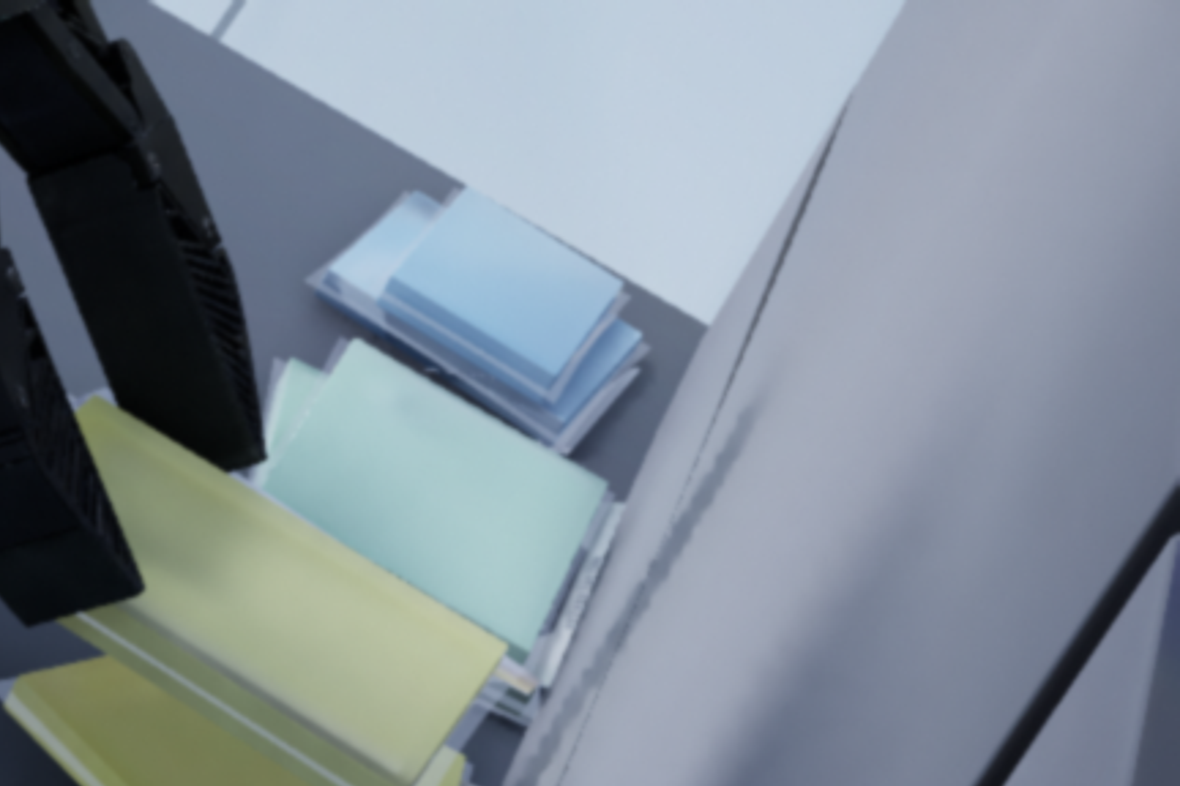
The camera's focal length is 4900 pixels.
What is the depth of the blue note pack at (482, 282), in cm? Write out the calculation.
Real size ≈ 5.5 cm
Endpoints: (415, 240), (588, 349)
Size in the image = √((588 - 415)² + (349 - 240)²) = 204 px
Depth = focal length · real size / size in the image = 4900 · 5.5 / 204 = 132.1 cm
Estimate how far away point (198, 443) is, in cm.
103.0
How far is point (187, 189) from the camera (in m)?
1.030
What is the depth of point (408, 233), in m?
1.330
